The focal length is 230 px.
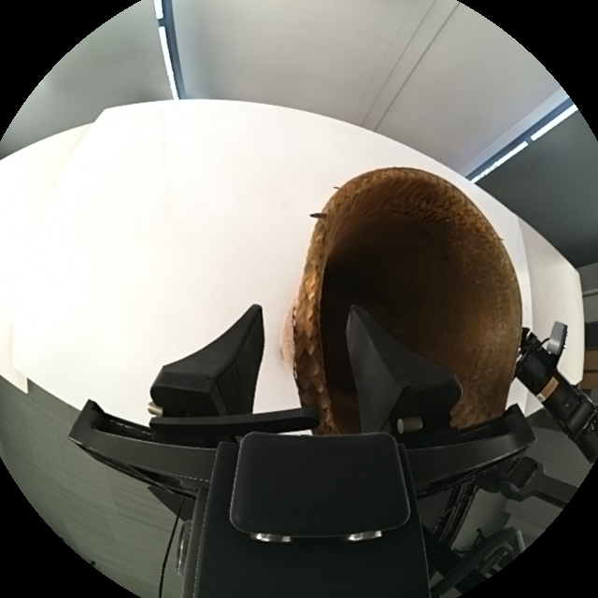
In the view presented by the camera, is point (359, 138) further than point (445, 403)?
Yes

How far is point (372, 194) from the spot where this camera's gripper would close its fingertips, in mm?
99

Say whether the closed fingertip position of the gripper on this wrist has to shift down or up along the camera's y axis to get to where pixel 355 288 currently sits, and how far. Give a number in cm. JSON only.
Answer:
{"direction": "up", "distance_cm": 2.7}

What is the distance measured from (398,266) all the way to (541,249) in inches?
38.99

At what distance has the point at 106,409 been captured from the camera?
0.273m

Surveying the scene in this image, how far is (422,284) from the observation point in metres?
0.278

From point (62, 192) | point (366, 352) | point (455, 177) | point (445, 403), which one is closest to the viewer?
point (445, 403)

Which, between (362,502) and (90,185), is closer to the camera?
(362,502)

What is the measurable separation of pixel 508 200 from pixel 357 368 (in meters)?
1.727

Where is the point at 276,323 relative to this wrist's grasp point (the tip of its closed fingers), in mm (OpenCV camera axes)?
(-39, 28, 230)

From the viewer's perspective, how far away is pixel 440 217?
0.616 ft

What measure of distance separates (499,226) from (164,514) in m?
2.092

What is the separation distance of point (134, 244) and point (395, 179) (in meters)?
0.401

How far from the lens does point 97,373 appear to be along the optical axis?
281 millimetres

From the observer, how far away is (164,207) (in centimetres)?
34.6

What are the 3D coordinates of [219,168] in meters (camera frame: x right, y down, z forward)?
(-0.151, -0.247, 0.376)

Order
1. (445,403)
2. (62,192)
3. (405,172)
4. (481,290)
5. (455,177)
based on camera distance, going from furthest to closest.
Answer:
(455,177) > (62,192) > (481,290) > (405,172) > (445,403)

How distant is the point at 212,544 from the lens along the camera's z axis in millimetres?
17

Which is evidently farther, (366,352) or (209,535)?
(366,352)

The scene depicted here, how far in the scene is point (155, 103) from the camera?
0.377m

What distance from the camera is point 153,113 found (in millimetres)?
372

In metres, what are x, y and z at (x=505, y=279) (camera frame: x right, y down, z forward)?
(0.223, -0.021, 0.182)

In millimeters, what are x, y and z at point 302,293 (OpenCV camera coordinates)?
(2, -3, 115)

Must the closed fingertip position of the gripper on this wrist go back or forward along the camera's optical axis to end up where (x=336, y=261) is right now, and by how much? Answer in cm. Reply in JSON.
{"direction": "forward", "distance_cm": 21.2}

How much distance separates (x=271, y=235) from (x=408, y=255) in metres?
0.218

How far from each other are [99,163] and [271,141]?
0.411 metres

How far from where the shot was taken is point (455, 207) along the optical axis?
0.564ft
